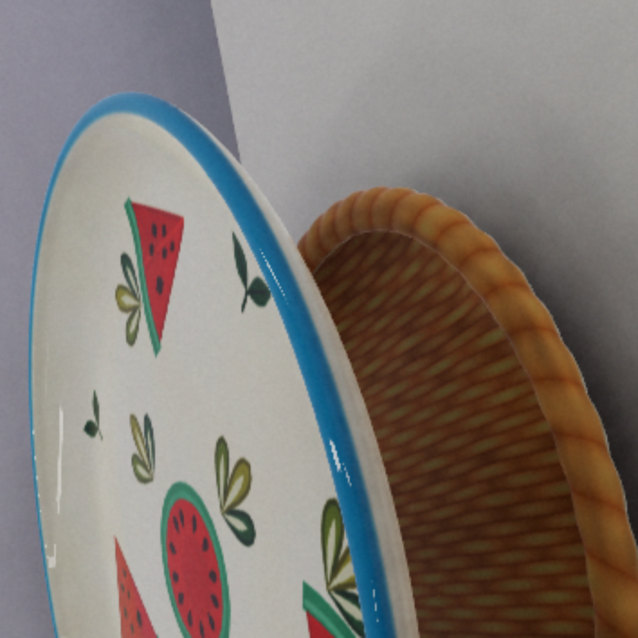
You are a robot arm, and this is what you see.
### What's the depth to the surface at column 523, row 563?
Approximately 17.1 cm

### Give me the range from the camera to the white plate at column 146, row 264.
Approximately 20.0 cm

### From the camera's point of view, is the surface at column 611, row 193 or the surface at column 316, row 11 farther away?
The surface at column 316, row 11

